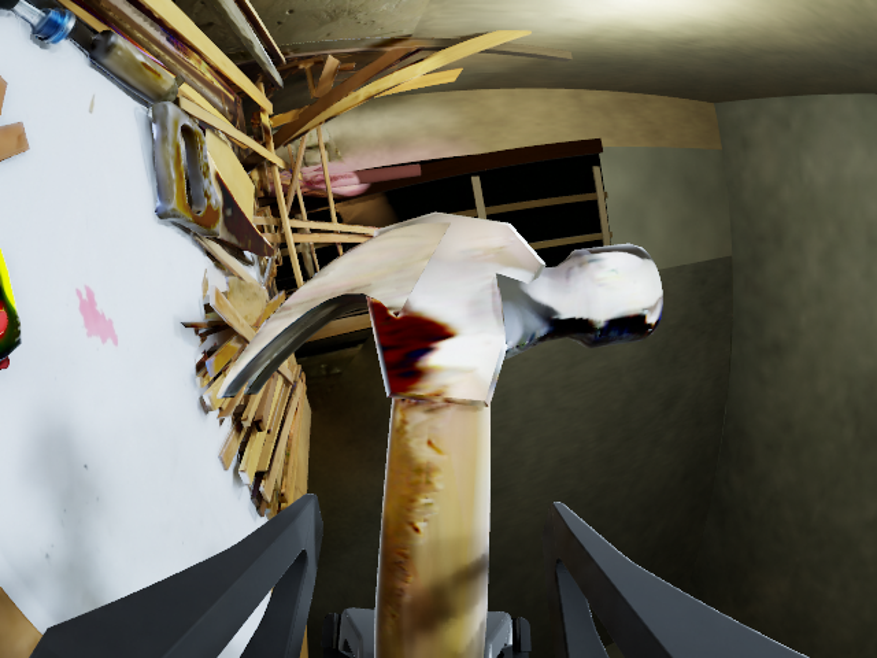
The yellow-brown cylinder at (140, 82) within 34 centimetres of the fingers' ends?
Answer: nope
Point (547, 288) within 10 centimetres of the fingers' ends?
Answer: yep
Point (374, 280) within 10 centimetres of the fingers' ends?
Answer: yep
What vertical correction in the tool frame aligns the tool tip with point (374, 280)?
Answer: up by 5.9 centimetres
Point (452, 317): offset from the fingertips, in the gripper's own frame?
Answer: right by 0.4 centimetres, then up by 5.1 centimetres, then forward by 1.1 centimetres
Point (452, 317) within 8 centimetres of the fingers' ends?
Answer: yep
